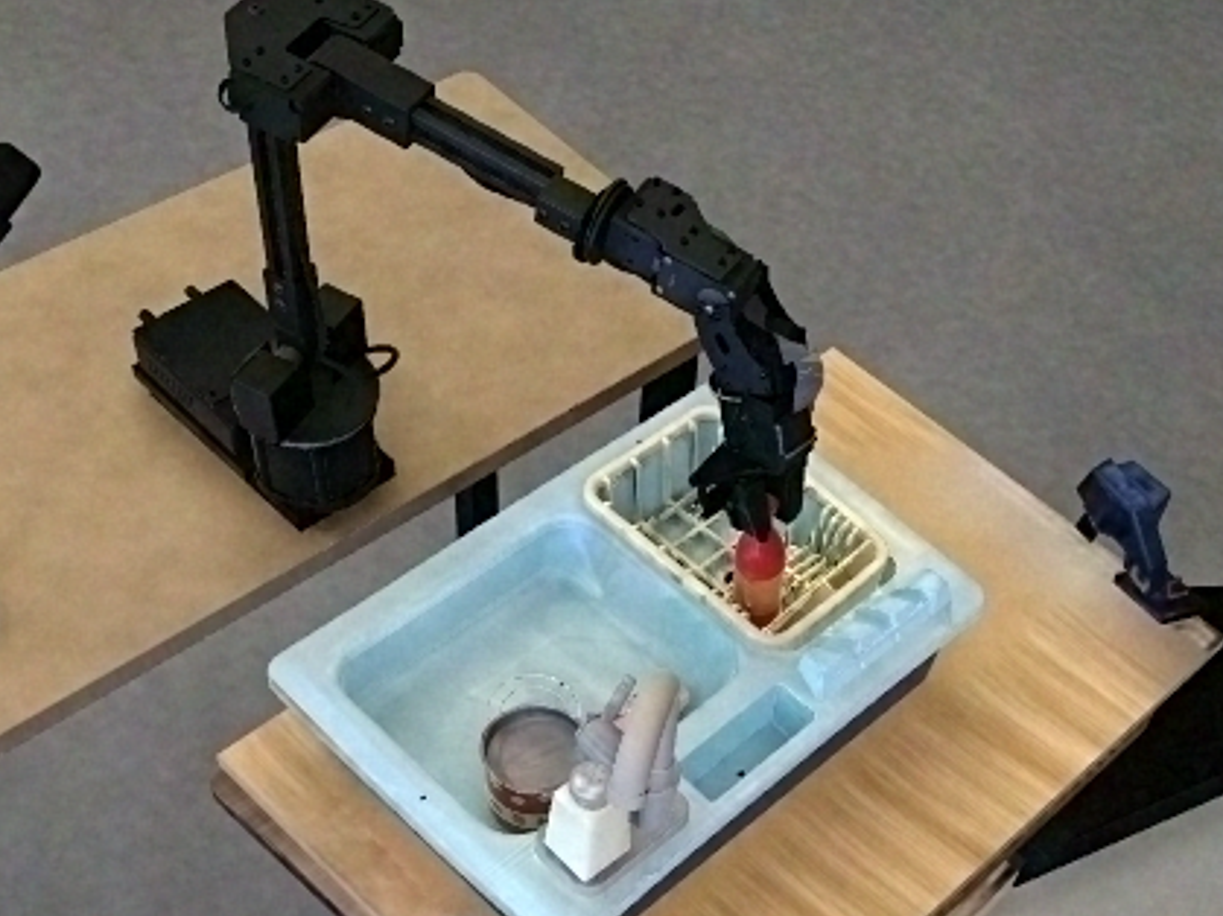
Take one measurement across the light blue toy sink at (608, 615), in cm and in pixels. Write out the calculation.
Real size ≈ 26.7 cm
Endpoints: (514, 501), (767, 807)
Size in the image = sqrt((767 - 514)^2 + (807 - 501)^2) = 397 px
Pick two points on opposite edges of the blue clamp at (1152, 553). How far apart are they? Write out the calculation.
Real size ≈ 13.2 cm
Endpoints: (1094, 468), (1194, 615)
Size in the image = sqrt((1194 - 1094)^2 + (615 - 468)^2) = 178 px
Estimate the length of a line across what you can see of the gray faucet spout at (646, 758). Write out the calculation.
Real size ≈ 7.9 cm
Endpoints: (631, 810), (673, 671)
Size in the image = sqrt((673 - 631)^2 + (810 - 671)^2) = 145 px
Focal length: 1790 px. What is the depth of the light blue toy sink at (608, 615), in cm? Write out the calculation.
Distance = focal length * real size / size in the image = 1790 * 26.7 / 397 = 120.4 cm
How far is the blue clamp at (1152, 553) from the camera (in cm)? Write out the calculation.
Distance = focal length * real size / size in the image = 1790 * 13.2 / 178 = 132.7 cm
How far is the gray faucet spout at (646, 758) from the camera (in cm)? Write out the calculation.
Distance = focal length * real size / size in the image = 1790 * 7.9 / 145 = 97.5 cm
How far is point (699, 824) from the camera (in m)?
1.069
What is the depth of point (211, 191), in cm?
148.1
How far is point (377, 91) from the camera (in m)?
0.984
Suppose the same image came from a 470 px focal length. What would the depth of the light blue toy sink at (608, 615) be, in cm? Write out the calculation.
Distance = focal length * real size / size in the image = 470 * 26.7 / 397 = 31.6 cm
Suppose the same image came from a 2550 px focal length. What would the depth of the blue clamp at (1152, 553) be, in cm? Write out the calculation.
Distance = focal length * real size / size in the image = 2550 * 13.2 / 178 = 189.1 cm
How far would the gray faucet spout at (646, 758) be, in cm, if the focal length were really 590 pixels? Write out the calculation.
Distance = focal length * real size / size in the image = 590 * 7.9 / 145 = 32.1 cm
